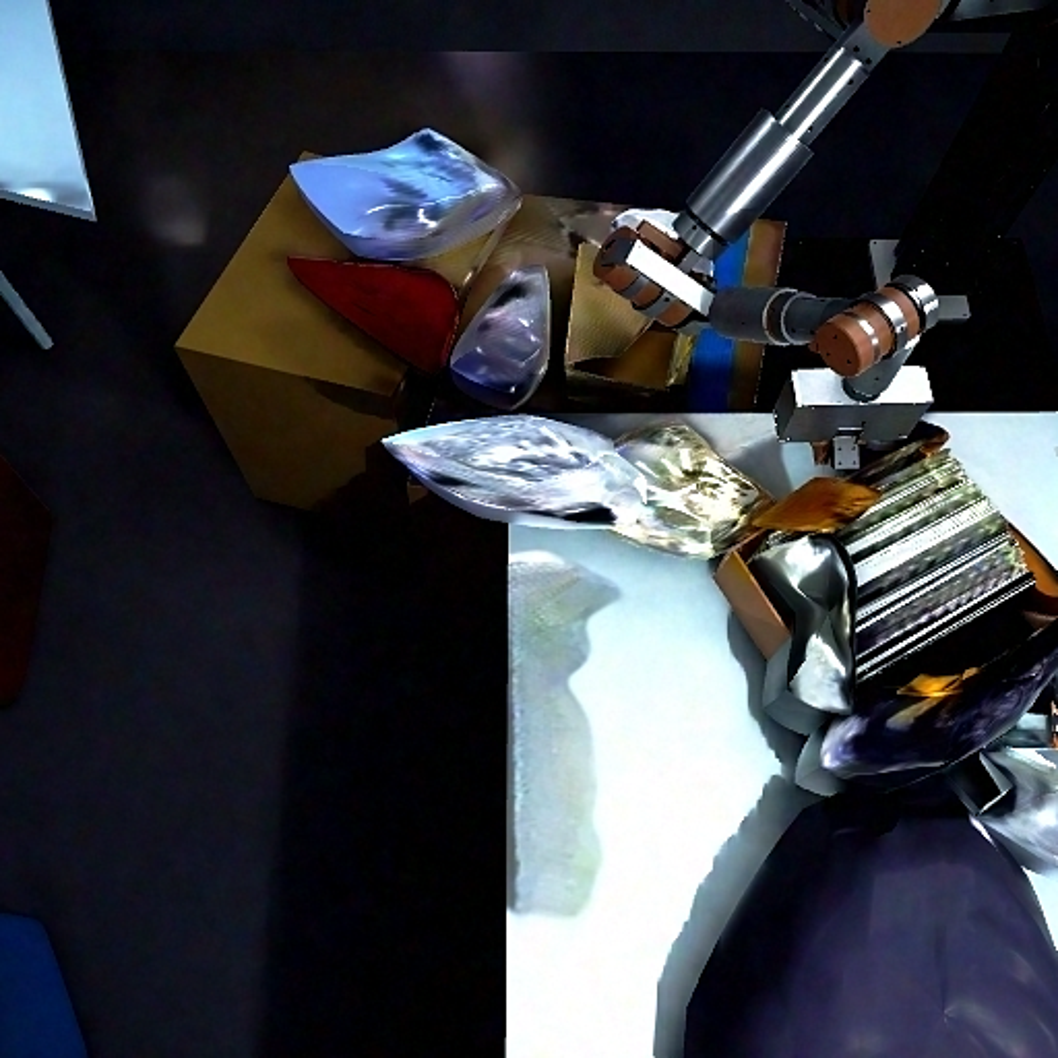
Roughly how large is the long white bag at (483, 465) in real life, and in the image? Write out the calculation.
True size ≈ 31.6 cm
Edges: (395, 457), (646, 482)
Size in pixels = √((646 − 395)² + (482 − 457)²) = 252 px
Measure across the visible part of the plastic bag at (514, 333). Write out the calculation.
True size ≈ 13.3 cm
Edges: (475, 314), (549, 351)
Size in pixels = √((549 − 475)² + (351 − 314)²) = 83 px
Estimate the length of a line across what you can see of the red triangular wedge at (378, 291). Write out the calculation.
True size ≈ 13.2 cm
Edges: (353, 328), (398, 264)
Size in pixels = √((398 − 353)² + (328 − 264)²) = 78 px
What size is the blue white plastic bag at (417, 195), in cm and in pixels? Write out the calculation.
True size ≈ 31.0 cm
Edges: (321, 221), (501, 173)
Size in pixels = √((501 − 321)² + (221 − 173)²) = 186 px
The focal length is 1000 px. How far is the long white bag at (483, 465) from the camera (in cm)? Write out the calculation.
Depth = focal length × true size ÷ size in pixels = 1000 × 31.6 ÷ 252 = 125.4 cm
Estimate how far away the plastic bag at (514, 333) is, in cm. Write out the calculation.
Depth = focal length × true size ÷ size in pixels = 1000 × 13.3 ÷ 83 = 160.2 cm
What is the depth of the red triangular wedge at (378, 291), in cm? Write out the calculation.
Depth = focal length × true size ÷ size in pixels = 1000 × 13.2 ÷ 78 = 169.2 cm
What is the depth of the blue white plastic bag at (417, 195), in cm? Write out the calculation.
Depth = focal length × true size ÷ size in pixels = 1000 × 31.0 ÷ 186 = 166.7 cm
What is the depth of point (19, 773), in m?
1.92
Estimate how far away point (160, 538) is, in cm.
212.3
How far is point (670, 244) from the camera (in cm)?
111.7
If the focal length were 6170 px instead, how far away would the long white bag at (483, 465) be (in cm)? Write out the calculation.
Depth = focal length × true size ÷ size in pixels = 6170 × 31.6 ÷ 252 = 773.7 cm
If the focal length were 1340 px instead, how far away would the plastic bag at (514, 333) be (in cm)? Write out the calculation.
Depth = focal length × true size ÷ size in pixels = 1340 × 13.3 ÷ 83 = 214.7 cm
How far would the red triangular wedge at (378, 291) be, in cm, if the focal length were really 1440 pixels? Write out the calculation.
Depth = focal length × true size ÷ size in pixels = 1440 × 13.2 ÷ 78 = 243.7 cm
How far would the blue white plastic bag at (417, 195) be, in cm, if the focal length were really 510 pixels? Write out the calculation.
Depth = focal length × true size ÷ size in pixels = 510 × 31.0 ÷ 186 = 85.0 cm
